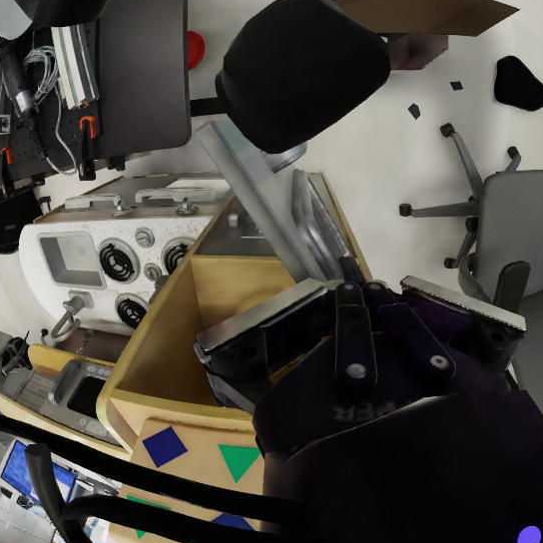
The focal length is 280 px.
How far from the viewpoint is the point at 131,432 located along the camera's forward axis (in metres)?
0.23

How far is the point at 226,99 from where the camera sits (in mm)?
28

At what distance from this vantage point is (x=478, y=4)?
0.932ft

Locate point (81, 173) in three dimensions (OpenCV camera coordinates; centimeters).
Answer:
(-30.8, -15.2, 36.2)

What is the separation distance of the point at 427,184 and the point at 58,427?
1410 mm

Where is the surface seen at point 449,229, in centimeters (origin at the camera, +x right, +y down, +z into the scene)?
(82.4, -19.1, 111.3)

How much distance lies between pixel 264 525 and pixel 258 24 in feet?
0.26

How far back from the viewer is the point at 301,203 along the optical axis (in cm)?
19.0

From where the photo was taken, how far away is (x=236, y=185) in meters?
0.12

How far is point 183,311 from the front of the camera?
0.40 m

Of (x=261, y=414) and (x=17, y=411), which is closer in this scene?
(x=261, y=414)

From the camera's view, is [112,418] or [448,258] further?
[448,258]

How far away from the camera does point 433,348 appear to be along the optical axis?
0.247ft

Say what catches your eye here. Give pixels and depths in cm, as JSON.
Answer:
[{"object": "silver aluminium extrusion", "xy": [66, 57], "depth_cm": 26.5}, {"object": "grey cable", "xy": [46, 87], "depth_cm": 29.3}, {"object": "carton", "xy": [432, 5], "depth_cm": 31.7}, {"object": "chair", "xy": [510, 265], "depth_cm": 44.6}]

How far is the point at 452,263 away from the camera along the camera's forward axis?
3.709 ft

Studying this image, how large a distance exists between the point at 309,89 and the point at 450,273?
1.51 metres

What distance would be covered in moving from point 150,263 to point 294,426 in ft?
2.20

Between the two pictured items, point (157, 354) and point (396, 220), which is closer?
point (157, 354)
